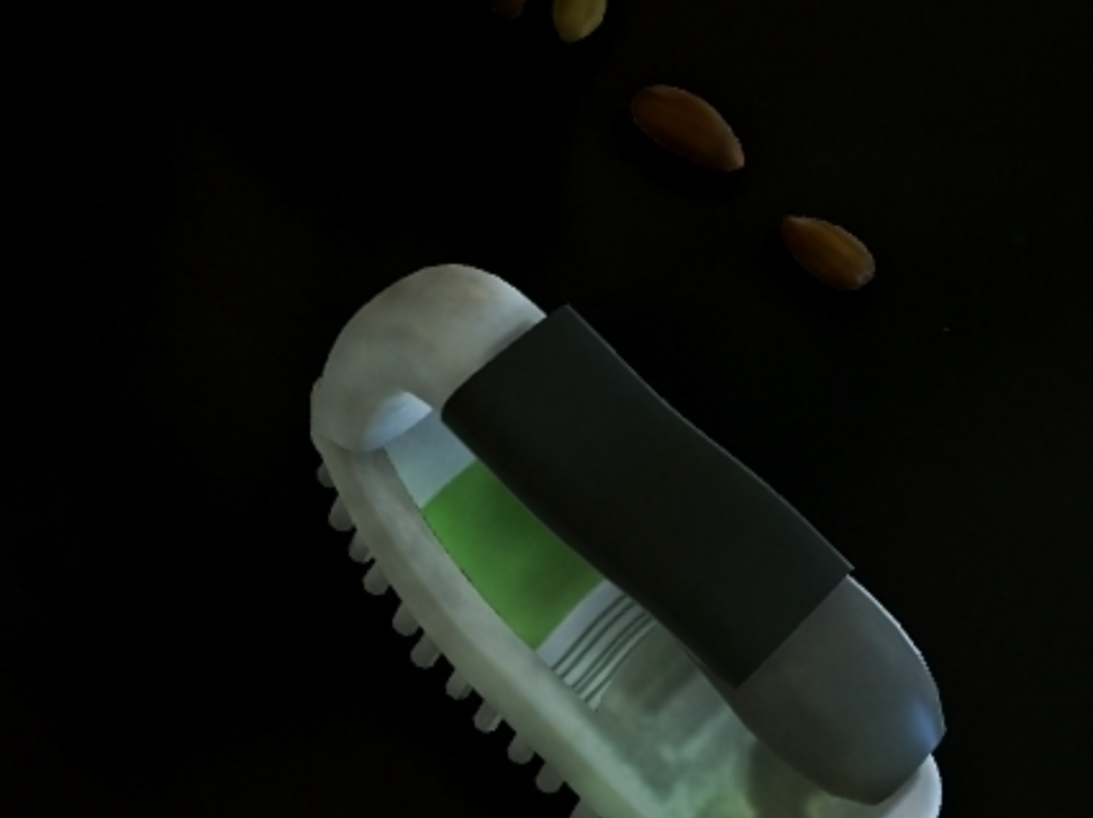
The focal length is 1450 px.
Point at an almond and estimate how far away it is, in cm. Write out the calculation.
Pixel: (665, 106)
Edges: (633, 98), (741, 152)
Apparent size = sqrt((741 - 633)**2 + (152 - 98)**2) = 121 px
Physical size ~ 2.2 cm
Distance = focal length * physical size / apparent size = 1450 * 2.2 / 121 = 26.4 cm
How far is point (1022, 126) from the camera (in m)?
0.29
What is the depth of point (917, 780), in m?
0.20
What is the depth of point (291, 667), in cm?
21.4
